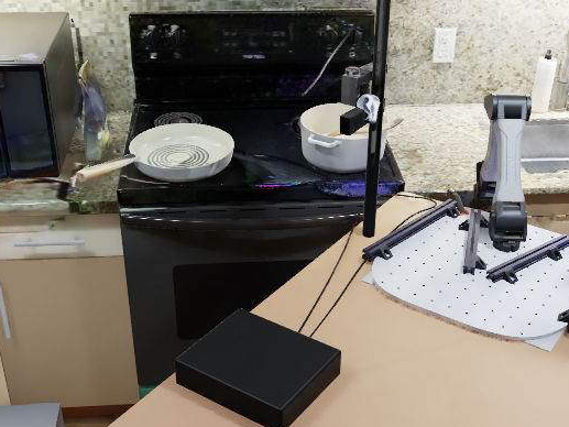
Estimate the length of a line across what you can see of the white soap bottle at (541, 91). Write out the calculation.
Actual size ≈ 18.8 cm
Endpoints: (537, 114), (547, 59)
Size in pixels = √((547 − 537)² + (114 − 59)²) = 56 px
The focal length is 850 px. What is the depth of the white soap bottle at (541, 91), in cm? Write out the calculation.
Distance = focal length × actual size / size in pixels = 850 × 18.8 / 56 = 285.4 cm
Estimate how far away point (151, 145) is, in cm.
241.6
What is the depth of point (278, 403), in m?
1.459
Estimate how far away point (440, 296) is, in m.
1.816
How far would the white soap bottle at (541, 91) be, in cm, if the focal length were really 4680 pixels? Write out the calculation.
Distance = focal length × actual size / size in pixels = 4680 × 18.8 / 56 = 1571.1 cm
